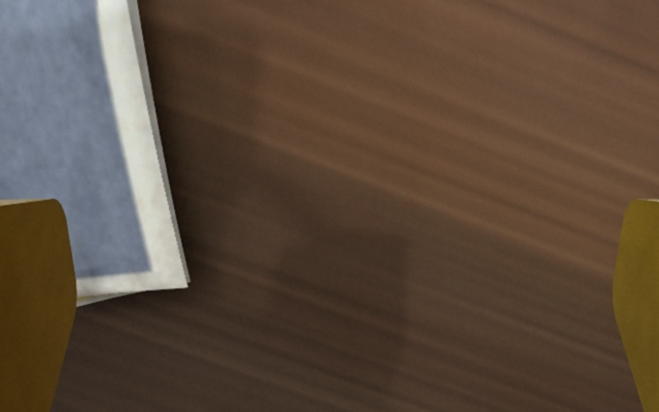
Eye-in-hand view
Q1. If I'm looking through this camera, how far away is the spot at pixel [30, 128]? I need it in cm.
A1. about 20.0 centimetres

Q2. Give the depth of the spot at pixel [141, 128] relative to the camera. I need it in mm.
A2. about 200 millimetres

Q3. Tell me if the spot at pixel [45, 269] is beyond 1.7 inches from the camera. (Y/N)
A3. Y

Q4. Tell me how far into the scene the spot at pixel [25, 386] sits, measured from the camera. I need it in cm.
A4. about 7.7 centimetres

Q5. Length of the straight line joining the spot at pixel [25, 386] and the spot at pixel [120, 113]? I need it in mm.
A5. about 131 millimetres

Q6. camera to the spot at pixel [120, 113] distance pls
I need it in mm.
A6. about 199 millimetres

